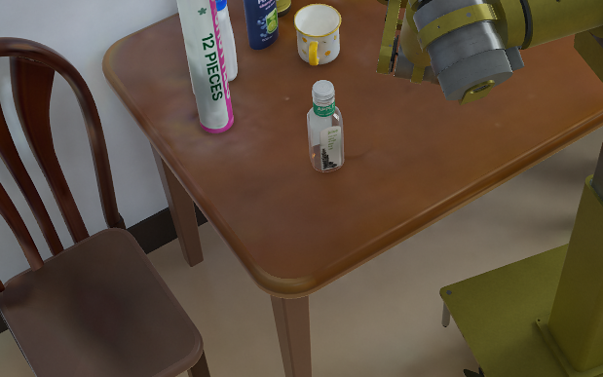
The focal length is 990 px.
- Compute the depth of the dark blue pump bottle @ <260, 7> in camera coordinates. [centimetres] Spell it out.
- two hundred eight centimetres
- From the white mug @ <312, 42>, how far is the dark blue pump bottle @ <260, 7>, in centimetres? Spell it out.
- thirteen centimetres
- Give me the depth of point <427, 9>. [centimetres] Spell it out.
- one hundred twenty-nine centimetres
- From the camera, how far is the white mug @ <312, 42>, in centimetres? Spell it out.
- two hundred seven centimetres
